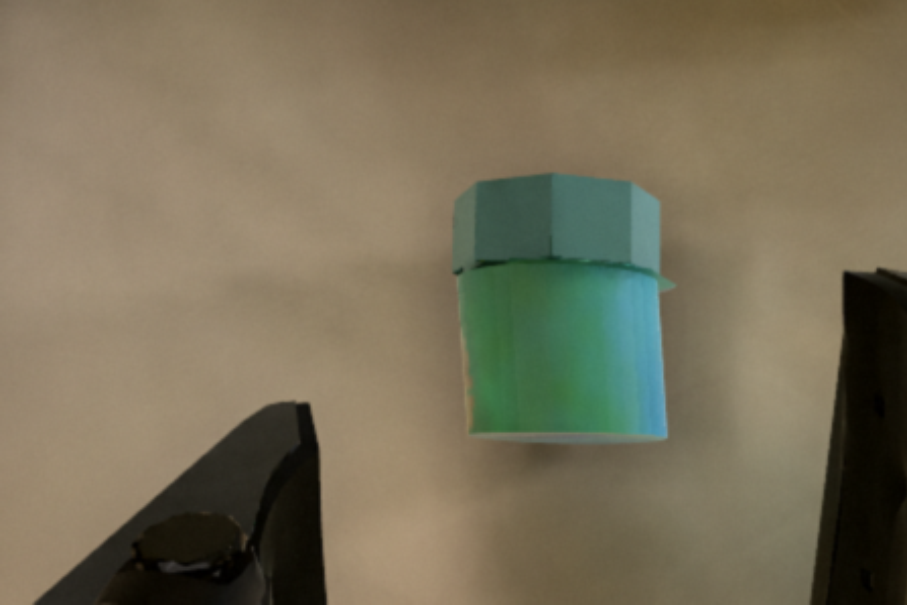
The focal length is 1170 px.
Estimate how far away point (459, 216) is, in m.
0.16
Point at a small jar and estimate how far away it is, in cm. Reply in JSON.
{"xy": [569, 333], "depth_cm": 14.5}
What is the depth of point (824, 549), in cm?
12.2
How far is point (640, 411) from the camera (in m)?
0.15
